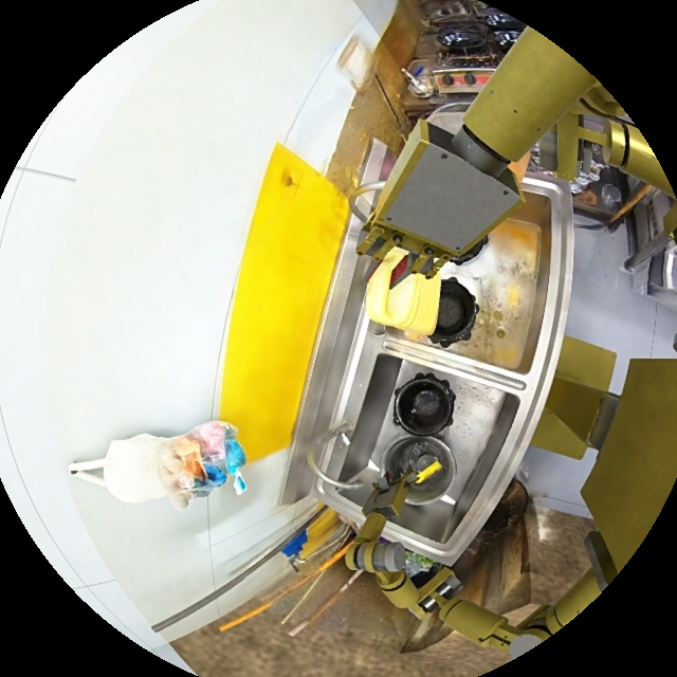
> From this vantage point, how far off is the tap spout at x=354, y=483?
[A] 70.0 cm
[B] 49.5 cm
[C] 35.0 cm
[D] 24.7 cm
B
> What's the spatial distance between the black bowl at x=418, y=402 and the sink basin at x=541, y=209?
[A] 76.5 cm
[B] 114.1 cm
A
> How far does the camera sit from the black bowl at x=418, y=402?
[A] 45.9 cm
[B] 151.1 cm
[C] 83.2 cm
C
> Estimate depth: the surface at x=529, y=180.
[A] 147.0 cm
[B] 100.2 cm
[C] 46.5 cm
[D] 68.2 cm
C
